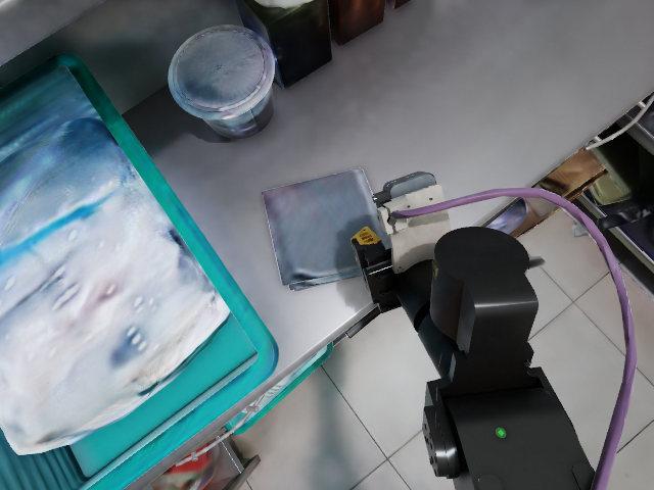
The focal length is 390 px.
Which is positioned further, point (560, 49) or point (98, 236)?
point (560, 49)

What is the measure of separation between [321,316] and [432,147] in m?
0.286

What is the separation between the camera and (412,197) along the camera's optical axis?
323mm

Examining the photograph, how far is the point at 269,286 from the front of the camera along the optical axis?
20.54 inches

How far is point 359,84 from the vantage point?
591mm

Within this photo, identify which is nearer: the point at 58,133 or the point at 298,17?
the point at 58,133

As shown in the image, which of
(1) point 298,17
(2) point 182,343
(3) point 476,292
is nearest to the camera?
(3) point 476,292

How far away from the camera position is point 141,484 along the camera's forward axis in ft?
1.550

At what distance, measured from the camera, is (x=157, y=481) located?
82.7cm

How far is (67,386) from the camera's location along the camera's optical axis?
0.407m

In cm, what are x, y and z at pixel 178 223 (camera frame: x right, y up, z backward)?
(-14.9, 2.2, -39.1)

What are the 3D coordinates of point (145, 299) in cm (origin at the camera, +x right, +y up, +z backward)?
(-20.0, -6.0, -43.0)

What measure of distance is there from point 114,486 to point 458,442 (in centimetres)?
29.4

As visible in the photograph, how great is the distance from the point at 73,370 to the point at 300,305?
0.853 ft

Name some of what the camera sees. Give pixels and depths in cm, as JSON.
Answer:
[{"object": "dark tapered container", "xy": [307, 49], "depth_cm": 54.8}, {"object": "tub", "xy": [205, 79], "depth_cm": 50.1}]

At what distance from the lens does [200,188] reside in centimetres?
56.4

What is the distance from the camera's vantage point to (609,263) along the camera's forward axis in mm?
278

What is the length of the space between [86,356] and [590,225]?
1.585ft
